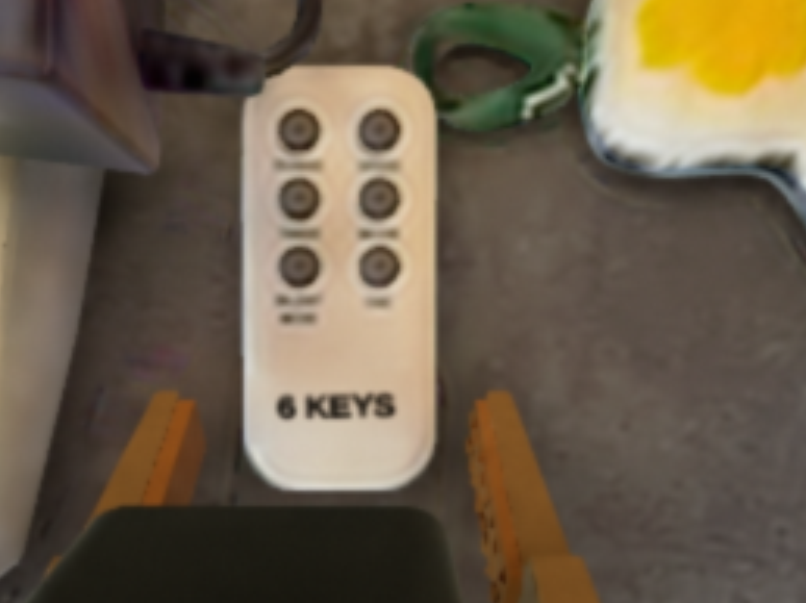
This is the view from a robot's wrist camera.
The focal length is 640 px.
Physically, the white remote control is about 8.2 centimetres in length.
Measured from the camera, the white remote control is 12.5 centimetres away.
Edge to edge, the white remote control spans 3.7 centimetres.
